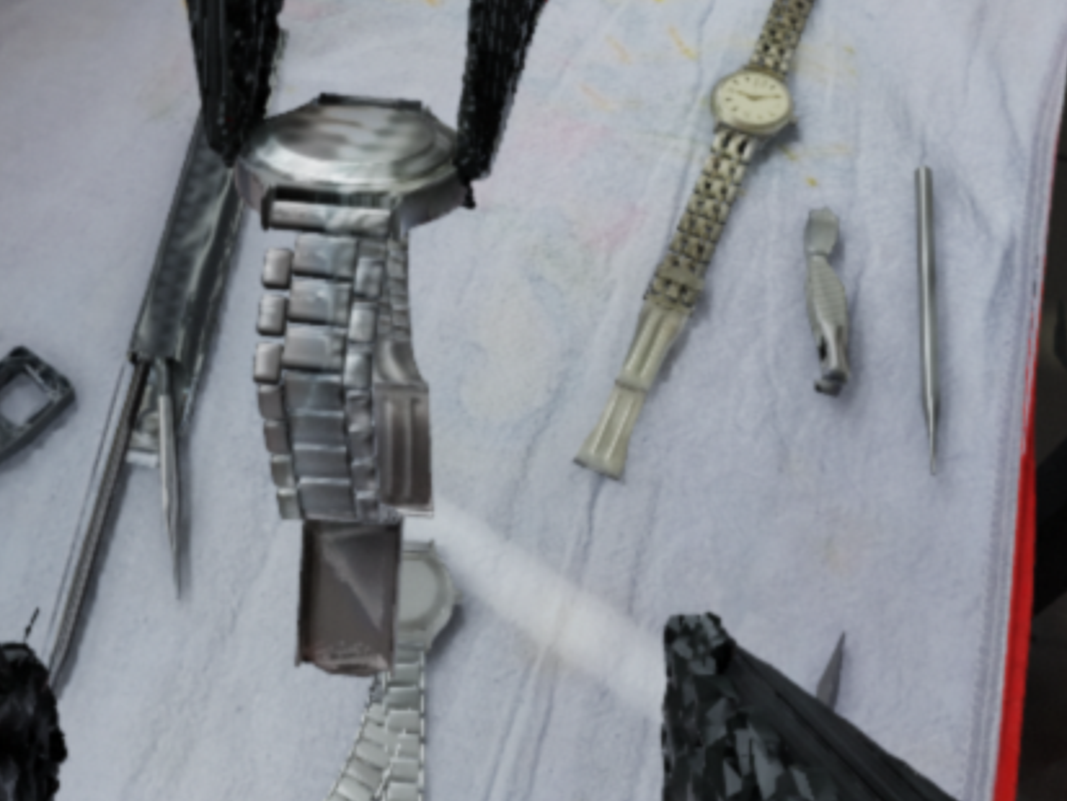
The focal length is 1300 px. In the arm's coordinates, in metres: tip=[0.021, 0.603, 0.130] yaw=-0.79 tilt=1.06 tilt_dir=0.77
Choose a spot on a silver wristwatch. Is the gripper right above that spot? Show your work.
Silver wristwatch: pixel (339, 195)
Going straight down, the gripper lands: below the image
Offset right in the image ≈ 0.000 m
Offset up in the image ≈ 0.086 m
Image right, in the arm's axes = (cos(yaw), sin(yaw)) = (cos(-0.79), sin(-0.79)) = (0.704, -0.710)
Image up, in the arm's axes = (-sin(yaw), cos(yaw)) = (0.710, 0.704)
Move = offset right × image right + offset up × image up = 0.000 × (0.704, -0.710) + 0.086 × (0.710, 0.704) = (0.061, 0.061) m
Target = tip + move = (0.021, 0.603) + (0.061, 0.061) = (0.082, 0.664) m
Length of the move = √(0.061² + 0.061²) = 0.086 m
Lined up (within 0.02 m)? 0.086 ≥ 0.02, so no
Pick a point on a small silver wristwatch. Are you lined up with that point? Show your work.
Small silver wristwatch: pixel (422, 569)
Going straight down, the gripper lands: below the image
Offset right in the image ≈ 0.022 m
Offset up in the image ≈ 0.099 m
Image right, in the arm's axes = (cos(yaw), sin(yaw)) = (cos(-0.79), sin(-0.79)) = (0.704, -0.710)
Image up, in the arm's axes = (-sin(yaw), cos(yaw)) = (0.710, 0.704)
Move = offset right × image right + offset up × image up = 0.022 × (0.704, -0.710) + 0.099 × (0.710, 0.704) = (0.086, 0.054) m
Target = tip + move = (0.021, 0.603) + (0.086, 0.054) = (0.107, 0.657) m
Length of the move = √(0.086² + 0.054²) = 0.102 m
Lined up (within 0.02 m)? 0.102 ≥ 0.02, so no
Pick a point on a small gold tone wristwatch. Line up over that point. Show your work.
Small gold tone wristwatch: pixel (758, 102)
Going straight down, the gripper lands: below the image
Offset right in the image ≈ 0.141 m
Offset up in the image ≈ 0.259 m
Image right, in the arm's axes = (cos(yaw), sin(yaw)) = (cos(-0.79), sin(-0.79)) = (0.704, -0.710)
Image up, in the arm's axes = (-sin(yaw), cos(yaw)) = (0.710, 0.704)
Move = offset right × image right + offset up × image up = 0.141 × (0.704, -0.710) + 0.259 × (0.710, 0.704) = (0.283, 0.082) m
Target = tip + move = (0.021, 0.603) + (0.283, 0.082) = (0.304, 0.685) m
Length of the move = √(0.283² + 0.082²) = 0.295 m
Lined up already (within 0.02 m)? 0.295 ≥ 0.02, so no
